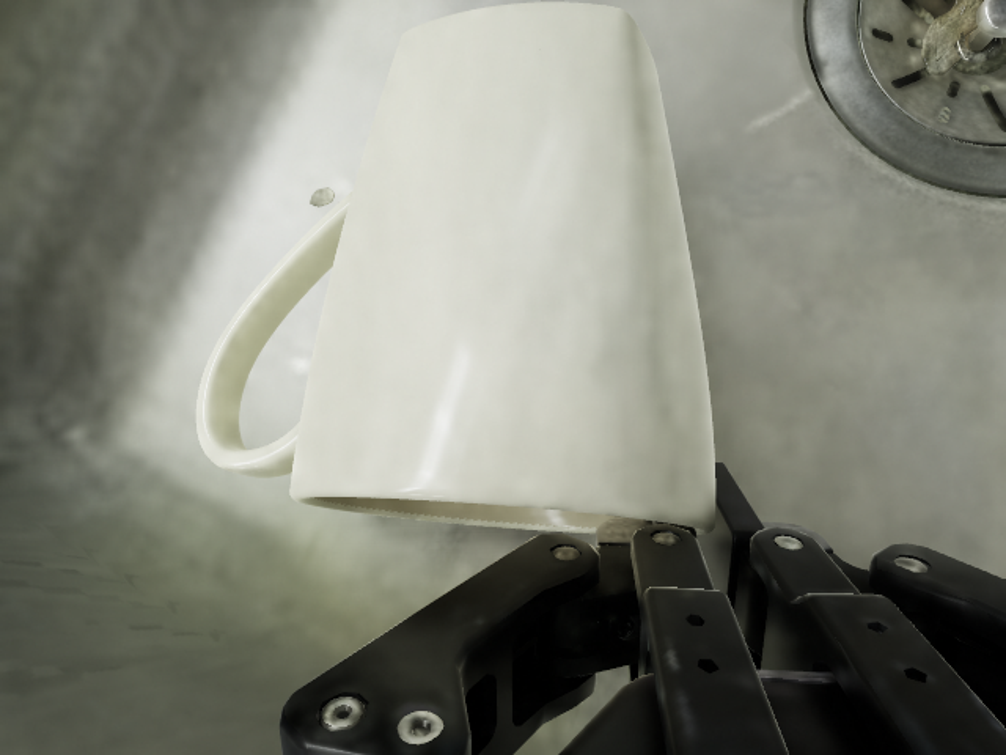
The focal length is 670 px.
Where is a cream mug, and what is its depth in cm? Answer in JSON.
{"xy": [502, 227], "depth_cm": 12.2}
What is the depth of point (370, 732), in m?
0.08
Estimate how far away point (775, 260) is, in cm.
20.1
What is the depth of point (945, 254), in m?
0.20
